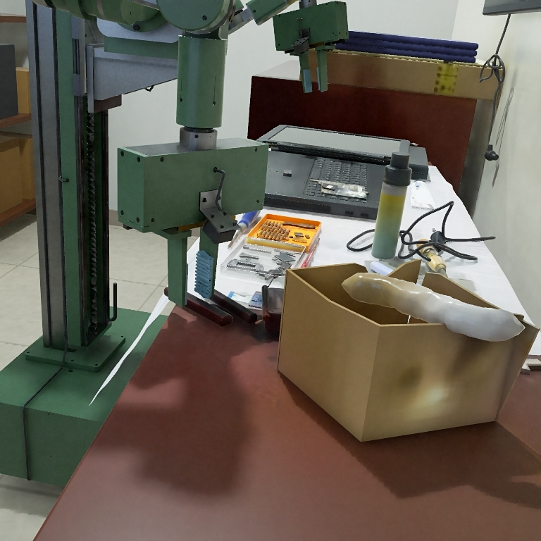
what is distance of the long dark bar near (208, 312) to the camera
0.65 m
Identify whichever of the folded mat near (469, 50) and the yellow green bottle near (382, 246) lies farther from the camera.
the folded mat
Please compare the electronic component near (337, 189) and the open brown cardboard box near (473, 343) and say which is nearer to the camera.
the open brown cardboard box
